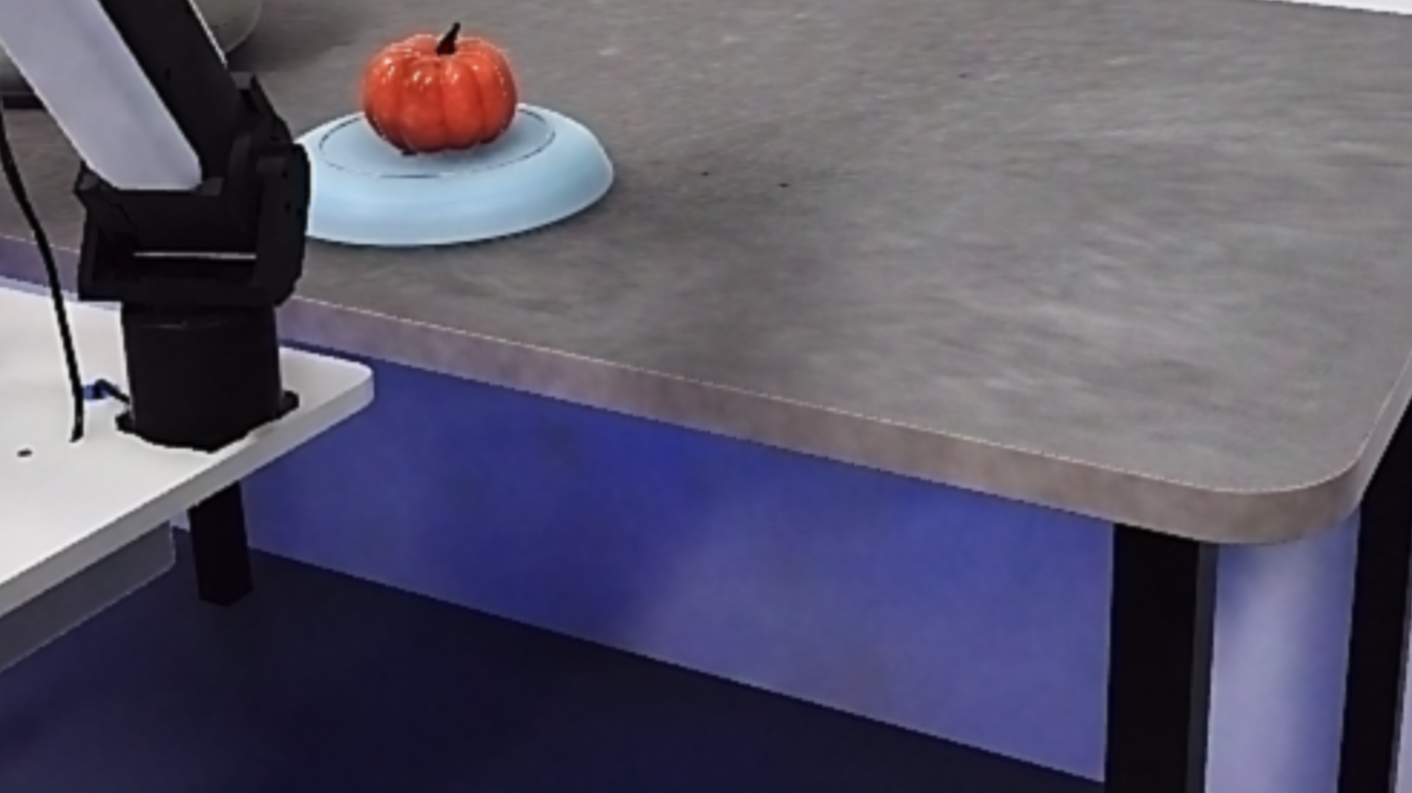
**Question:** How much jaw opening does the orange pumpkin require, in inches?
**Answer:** 3.3 inches.

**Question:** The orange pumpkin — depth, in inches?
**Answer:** 42.8 inches.

